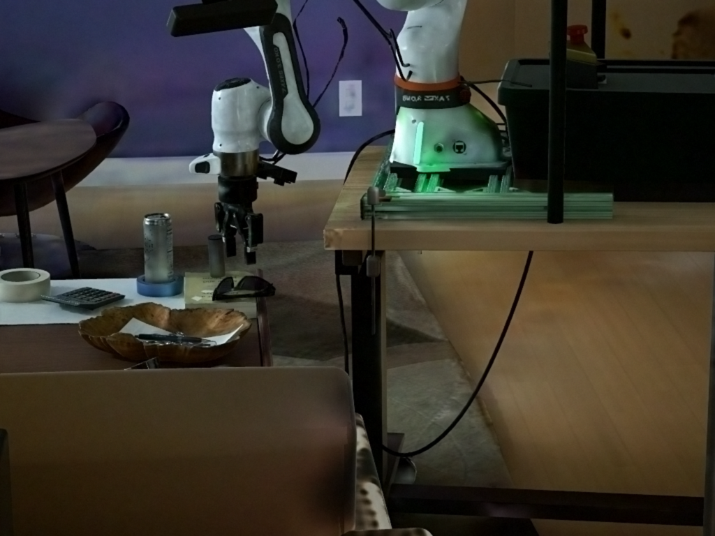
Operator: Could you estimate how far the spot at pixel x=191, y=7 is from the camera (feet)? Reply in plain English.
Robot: From where the picture was taken, the spot at pixel x=191, y=7 is about 10.5ft away.
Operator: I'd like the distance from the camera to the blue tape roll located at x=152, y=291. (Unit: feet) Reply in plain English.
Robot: The blue tape roll located at x=152, y=291 has a depth from the camera of 13.5ft.
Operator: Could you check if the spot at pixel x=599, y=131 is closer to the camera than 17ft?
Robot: Yes
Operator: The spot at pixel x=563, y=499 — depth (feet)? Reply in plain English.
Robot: The depth at the spot at pixel x=563, y=499 is 12.8ft.
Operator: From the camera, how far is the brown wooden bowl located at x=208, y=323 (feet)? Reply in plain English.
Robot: Relative to the camera, the brown wooden bowl located at x=208, y=323 sits at a depth of 12.7ft.
